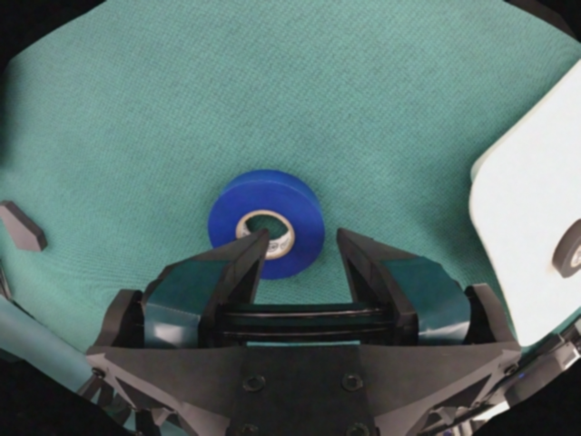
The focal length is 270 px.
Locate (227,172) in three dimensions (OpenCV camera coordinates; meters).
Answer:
(-0.040, -0.029, 0.168)

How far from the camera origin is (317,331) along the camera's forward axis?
83mm

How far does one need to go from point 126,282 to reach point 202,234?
0.115m

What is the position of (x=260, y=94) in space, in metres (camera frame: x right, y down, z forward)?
(-0.017, -0.071, 0.143)

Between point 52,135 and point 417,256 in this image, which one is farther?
point 52,135

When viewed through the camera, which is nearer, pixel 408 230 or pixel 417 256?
pixel 417 256

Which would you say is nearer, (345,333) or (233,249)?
(345,333)

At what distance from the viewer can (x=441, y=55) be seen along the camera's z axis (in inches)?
4.87

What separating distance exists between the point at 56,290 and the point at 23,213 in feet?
0.389

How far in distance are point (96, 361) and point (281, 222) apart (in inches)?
5.59

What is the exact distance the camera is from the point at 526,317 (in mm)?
230

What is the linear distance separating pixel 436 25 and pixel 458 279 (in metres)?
0.207

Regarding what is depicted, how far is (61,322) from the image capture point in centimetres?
29.2

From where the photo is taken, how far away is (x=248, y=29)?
4.87 inches

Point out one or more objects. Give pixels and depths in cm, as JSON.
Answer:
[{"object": "blue tape", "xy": [296, 198], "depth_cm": 15.5}]

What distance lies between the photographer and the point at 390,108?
0.144 metres

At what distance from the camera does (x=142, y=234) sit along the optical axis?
0.197 meters

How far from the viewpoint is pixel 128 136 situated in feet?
0.512
